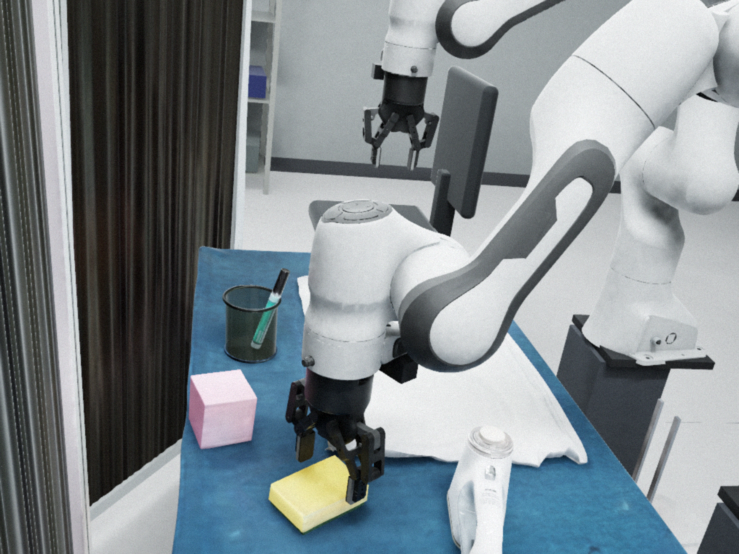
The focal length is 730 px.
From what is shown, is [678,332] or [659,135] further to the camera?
[678,332]

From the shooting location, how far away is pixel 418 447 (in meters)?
0.983

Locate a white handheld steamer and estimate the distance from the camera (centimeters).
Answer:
(473,497), 84.6 centimeters

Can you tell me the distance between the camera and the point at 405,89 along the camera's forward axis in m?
1.238

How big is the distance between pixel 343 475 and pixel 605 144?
49.0 cm

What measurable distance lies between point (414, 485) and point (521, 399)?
280 millimetres

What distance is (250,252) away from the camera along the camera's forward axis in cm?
155.1

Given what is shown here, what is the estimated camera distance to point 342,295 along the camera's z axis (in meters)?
0.727

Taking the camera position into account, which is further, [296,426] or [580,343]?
[580,343]

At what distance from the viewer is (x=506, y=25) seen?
3.651 feet

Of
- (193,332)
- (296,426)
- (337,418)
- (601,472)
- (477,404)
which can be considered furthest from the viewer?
(193,332)

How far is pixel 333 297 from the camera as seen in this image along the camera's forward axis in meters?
0.730

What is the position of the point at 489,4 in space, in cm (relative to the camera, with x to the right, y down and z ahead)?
(18.0, -40.7, 109.7)

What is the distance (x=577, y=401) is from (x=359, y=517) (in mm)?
656

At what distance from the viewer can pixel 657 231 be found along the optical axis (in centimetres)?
124.9

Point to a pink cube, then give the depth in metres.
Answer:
[217, 423], 0.936 metres

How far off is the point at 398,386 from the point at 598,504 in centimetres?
33.2

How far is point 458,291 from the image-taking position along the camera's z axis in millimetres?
659

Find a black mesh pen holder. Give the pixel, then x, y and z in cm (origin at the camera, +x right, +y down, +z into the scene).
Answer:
(250, 311), at (-17.9, 5.2, 110.7)

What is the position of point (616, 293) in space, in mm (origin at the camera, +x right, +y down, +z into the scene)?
(439, 29, 1304)
